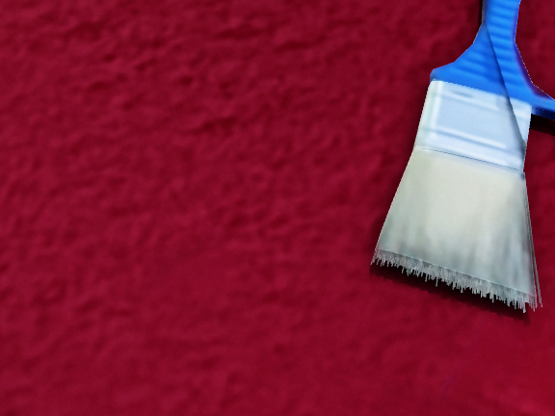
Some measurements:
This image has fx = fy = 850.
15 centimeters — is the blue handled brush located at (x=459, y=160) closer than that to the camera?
No
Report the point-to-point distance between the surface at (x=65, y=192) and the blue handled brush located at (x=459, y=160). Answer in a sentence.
The real-world distance between the surface at (x=65, y=192) and the blue handled brush located at (x=459, y=160) is approximately 15.2 centimeters.
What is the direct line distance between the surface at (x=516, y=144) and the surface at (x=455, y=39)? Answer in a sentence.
The estimated distance from the surface at (x=455, y=39) to the surface at (x=516, y=144) is 5.8 centimeters.
